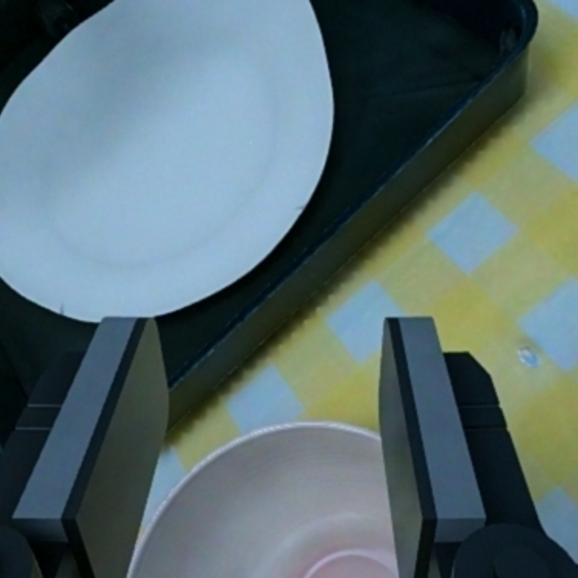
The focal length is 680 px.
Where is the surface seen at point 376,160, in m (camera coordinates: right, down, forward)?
(0.038, -0.056, 0.297)

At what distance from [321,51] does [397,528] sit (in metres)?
0.255

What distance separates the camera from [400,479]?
0.278 feet

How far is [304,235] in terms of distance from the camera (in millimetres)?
297

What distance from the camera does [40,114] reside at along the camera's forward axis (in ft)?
1.263

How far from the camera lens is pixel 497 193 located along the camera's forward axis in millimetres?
274

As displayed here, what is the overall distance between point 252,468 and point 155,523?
0.116ft

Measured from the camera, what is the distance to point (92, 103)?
38.1 centimetres

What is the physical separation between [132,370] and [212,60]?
0.971 feet

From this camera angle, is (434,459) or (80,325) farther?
(80,325)

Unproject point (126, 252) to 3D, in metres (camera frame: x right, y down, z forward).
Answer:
(-0.078, -0.018, 0.330)

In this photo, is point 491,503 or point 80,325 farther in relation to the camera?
point 80,325

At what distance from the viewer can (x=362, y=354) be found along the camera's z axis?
272 millimetres

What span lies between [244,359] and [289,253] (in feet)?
0.163

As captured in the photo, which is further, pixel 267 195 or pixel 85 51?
pixel 85 51

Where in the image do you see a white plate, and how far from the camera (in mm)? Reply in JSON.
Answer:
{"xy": [218, 97], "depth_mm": 344}

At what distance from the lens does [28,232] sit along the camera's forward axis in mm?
351

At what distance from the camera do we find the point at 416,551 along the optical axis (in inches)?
2.89
